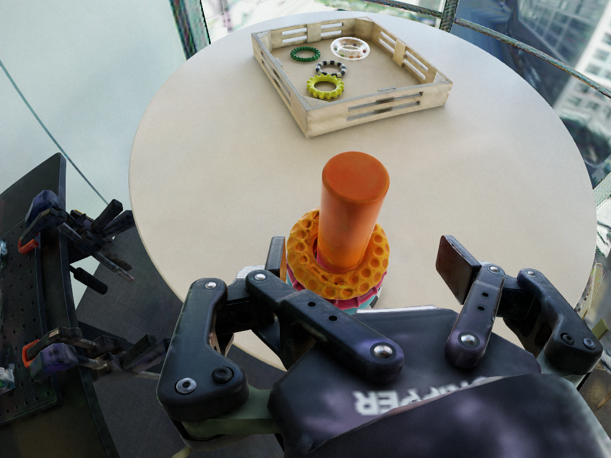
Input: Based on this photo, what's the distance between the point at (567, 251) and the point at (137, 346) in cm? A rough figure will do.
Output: Roughly 62 cm.
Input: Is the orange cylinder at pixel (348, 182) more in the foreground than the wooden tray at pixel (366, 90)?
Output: Yes.
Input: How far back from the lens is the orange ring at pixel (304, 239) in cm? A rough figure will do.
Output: Roughly 25 cm.
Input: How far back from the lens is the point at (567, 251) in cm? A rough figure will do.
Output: Roughly 35 cm.
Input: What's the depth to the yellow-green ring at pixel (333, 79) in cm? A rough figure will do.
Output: Roughly 50 cm.
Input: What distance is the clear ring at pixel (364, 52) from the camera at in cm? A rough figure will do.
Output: Roughly 54 cm.
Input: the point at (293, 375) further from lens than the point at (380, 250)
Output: No.
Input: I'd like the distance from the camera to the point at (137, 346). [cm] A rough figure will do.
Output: Roughly 32 cm.
